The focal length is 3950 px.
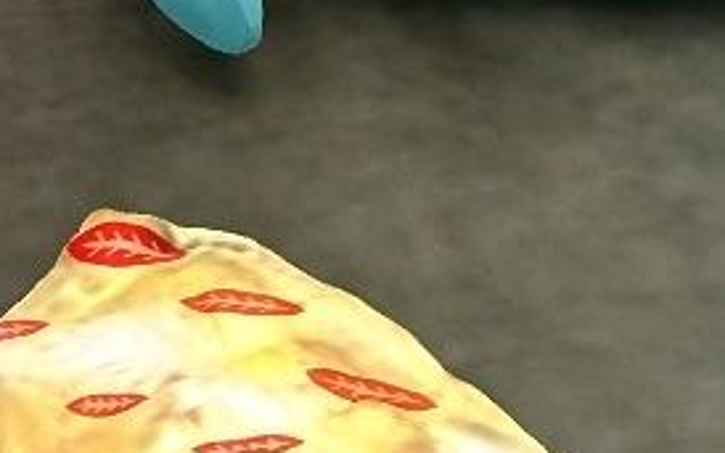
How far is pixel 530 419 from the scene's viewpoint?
2.477 ft

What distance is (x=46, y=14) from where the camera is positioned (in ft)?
2.87

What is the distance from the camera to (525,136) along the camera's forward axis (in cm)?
83.0

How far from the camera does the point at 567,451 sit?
0.75 meters

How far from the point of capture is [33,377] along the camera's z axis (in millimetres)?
722

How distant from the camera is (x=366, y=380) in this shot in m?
0.71

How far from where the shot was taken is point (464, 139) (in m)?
0.83

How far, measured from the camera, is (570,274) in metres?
0.79

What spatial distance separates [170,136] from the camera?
83.6 cm

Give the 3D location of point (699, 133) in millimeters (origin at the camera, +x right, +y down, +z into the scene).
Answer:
(71, -19, 828)
